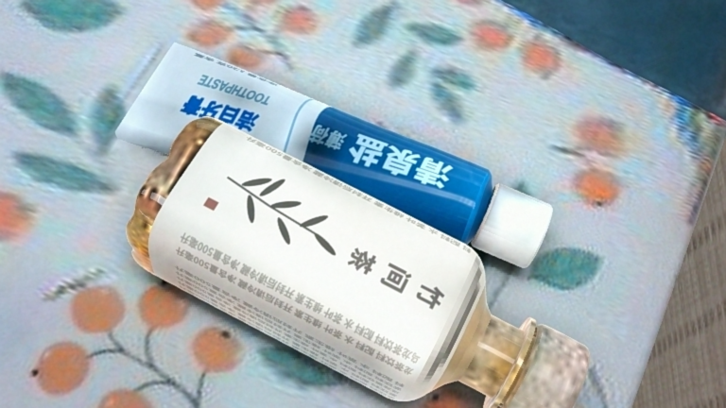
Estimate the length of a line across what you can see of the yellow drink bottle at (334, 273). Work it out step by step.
Real size ≈ 6.7 cm
Opposite edges: (296, 349), (373, 197)
Apparent size = √((373 - 296)² + (349 - 197)²) = 170 px
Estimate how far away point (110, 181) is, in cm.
38.4
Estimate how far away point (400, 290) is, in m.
0.312
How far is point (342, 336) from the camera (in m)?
0.311
